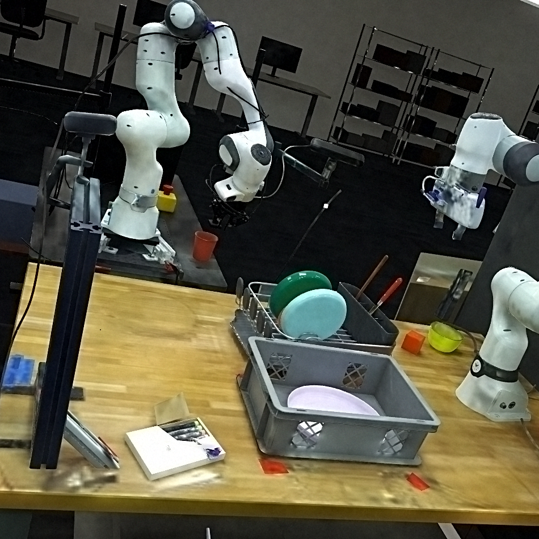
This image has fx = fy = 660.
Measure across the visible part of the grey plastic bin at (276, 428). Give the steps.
True span: about 45.9 cm
Opposite edges: (240, 392), (440, 420)
Apparent span = sqrt((440 - 240)^2 + (420 - 392)^2) = 202 px
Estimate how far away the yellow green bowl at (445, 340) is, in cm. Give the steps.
True span: about 10.5 cm
Opposite edges: (428, 330), (458, 345)
Apparent span = sqrt((458 - 428)^2 + (345 - 330)^2) = 34 px
Distance = focal length * true span / apparent span = 660 * 10.5 / 34 = 203.8 cm
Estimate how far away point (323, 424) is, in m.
1.374
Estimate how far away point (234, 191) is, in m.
1.997
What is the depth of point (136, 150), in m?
1.916
